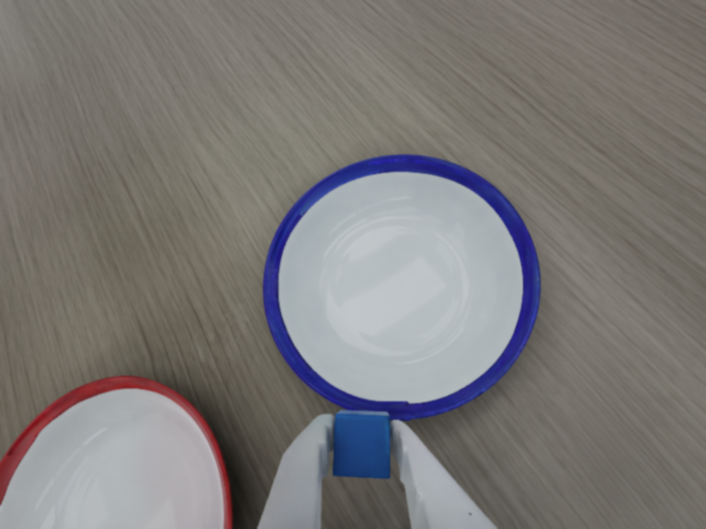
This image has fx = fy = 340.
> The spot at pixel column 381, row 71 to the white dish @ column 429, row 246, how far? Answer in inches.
6.1 in.
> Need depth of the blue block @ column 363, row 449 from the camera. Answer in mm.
118 mm.
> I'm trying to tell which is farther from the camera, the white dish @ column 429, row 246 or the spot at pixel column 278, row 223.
The spot at pixel column 278, row 223.
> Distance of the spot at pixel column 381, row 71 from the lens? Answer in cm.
26.8 cm.
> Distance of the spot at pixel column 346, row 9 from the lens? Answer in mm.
298 mm.
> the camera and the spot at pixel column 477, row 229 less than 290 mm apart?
Yep.
